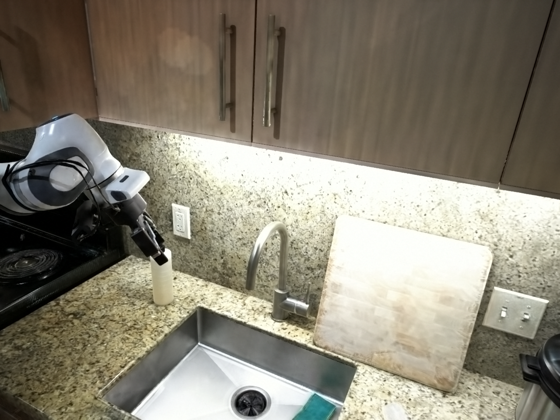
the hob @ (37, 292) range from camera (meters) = 1.160
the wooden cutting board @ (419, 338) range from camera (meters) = 0.984
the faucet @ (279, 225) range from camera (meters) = 1.013
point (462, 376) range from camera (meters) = 1.030
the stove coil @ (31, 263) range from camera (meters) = 1.278
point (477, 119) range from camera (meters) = 0.585
